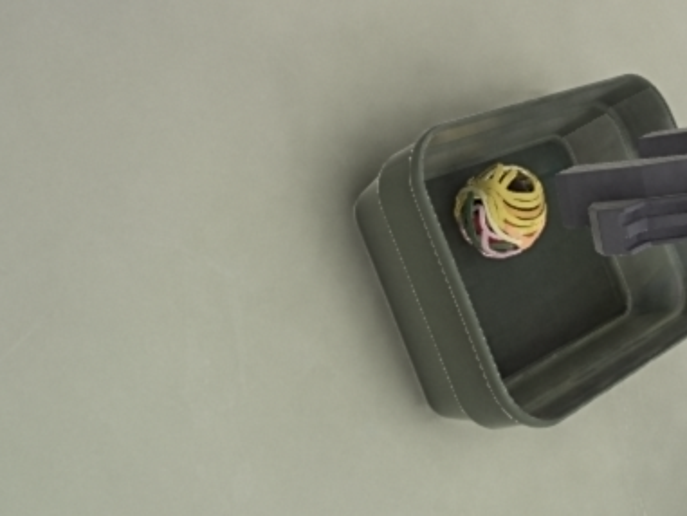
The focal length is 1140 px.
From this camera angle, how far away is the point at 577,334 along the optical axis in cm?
47.4

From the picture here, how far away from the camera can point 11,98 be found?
1.096 feet

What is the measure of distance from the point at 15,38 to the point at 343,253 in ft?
0.44

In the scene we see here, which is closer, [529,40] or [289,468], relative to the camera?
[289,468]

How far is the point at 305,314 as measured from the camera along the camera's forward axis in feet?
1.26

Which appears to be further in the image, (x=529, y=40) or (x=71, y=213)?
(x=529, y=40)

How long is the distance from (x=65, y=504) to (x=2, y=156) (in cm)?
9.9

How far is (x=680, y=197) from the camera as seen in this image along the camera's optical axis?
337 millimetres

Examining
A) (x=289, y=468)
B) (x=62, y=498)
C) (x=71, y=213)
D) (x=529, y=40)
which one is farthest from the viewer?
(x=529, y=40)

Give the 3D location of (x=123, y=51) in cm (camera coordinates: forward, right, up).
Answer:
(36.5, -7.1, 6.6)

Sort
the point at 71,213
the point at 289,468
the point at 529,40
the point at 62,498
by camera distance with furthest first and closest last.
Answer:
the point at 529,40
the point at 289,468
the point at 71,213
the point at 62,498

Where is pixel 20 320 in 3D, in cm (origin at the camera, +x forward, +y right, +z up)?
(31.8, -8.9, -1.7)

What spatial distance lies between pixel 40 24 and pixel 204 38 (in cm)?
6.1

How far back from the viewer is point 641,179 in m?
0.35

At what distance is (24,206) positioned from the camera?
0.33 m

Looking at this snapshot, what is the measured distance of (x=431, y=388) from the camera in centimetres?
39.9

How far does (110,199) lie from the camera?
34.7 cm

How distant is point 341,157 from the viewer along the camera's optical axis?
41.6cm

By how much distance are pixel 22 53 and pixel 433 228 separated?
0.14 meters

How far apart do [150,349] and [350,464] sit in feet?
0.27

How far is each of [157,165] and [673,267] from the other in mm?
242

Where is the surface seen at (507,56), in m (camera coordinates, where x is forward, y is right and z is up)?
(0.501, 0.073, 0.089)
